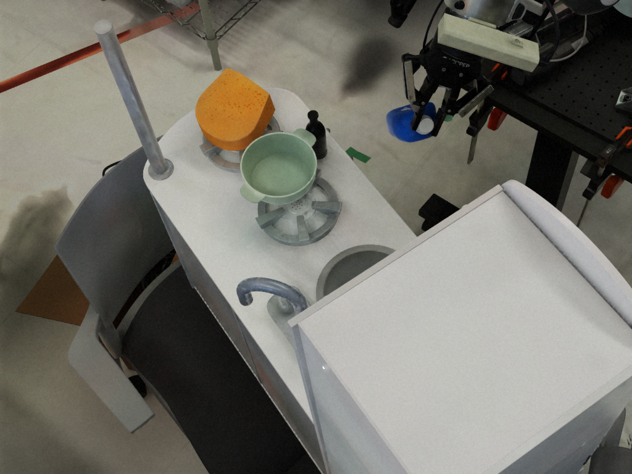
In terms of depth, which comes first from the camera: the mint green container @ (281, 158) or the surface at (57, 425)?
The mint green container @ (281, 158).

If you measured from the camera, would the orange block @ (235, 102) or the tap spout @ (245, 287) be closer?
The tap spout.

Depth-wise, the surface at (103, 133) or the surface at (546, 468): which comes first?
The surface at (546, 468).

